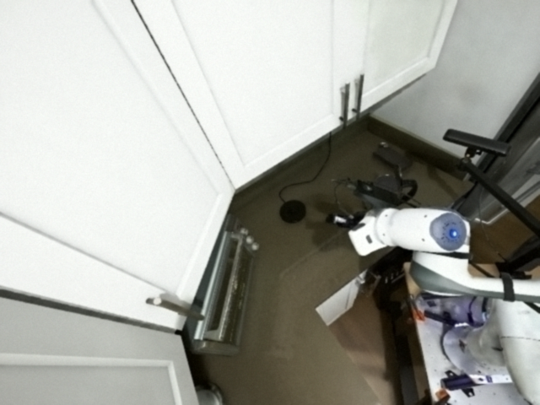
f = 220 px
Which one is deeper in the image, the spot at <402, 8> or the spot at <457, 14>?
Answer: My answer is the spot at <457, 14>.
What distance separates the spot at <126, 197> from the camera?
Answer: The spot at <126, 197> sits about 14.1 inches away.
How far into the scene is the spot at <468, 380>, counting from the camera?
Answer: Estimated at 29.7 inches.
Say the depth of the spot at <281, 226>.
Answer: The depth is 43.4 inches.
